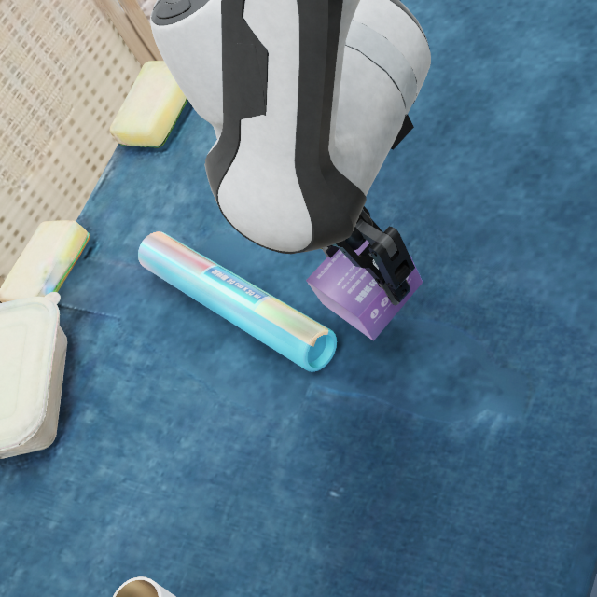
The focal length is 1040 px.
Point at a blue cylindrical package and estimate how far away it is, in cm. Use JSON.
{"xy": [288, 322], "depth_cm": 98.0}
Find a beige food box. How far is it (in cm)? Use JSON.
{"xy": [52, 404], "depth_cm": 108.4}
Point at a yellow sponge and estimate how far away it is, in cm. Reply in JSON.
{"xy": [159, 115], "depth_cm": 127.3}
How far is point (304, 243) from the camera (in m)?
0.63
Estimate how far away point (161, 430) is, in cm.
103.1
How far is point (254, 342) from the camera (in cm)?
104.4
